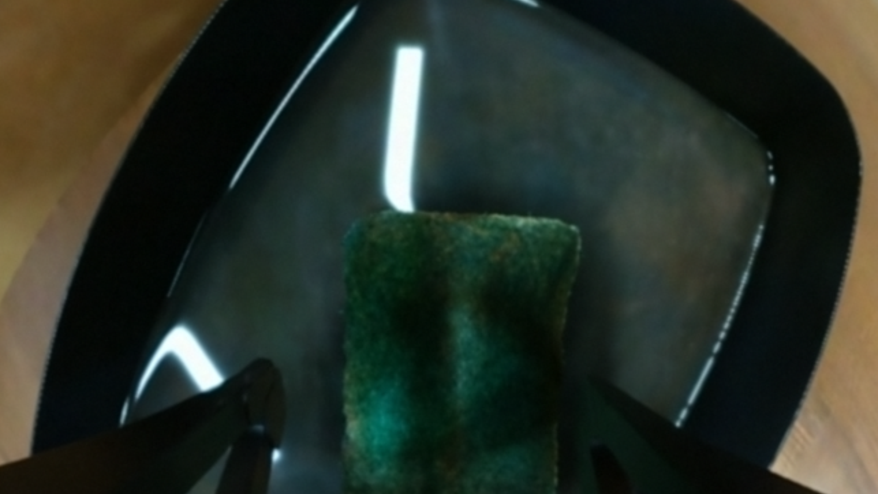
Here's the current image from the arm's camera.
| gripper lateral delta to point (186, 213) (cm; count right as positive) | -7 |
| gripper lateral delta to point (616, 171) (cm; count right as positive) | +6 |
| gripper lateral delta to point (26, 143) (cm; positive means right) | -15 |
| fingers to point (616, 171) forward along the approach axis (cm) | 5 |
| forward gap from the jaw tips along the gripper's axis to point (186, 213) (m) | 0.03 |
